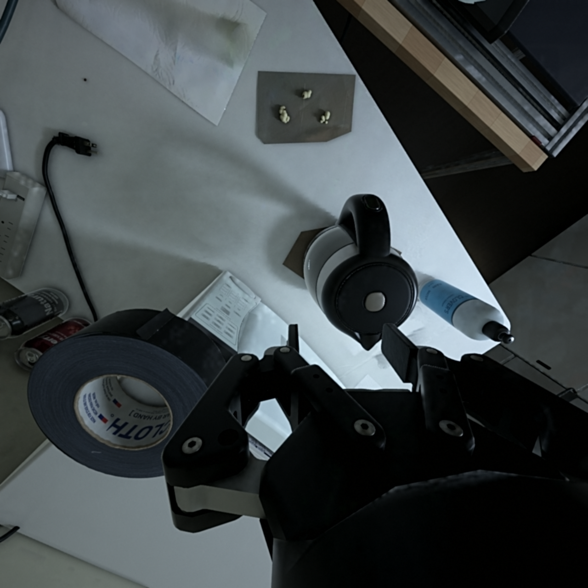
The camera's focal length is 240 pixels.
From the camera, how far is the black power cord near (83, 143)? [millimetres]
417 millimeters
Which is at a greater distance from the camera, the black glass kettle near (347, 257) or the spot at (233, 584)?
The spot at (233, 584)
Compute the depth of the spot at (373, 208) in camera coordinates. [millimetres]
296 millimeters
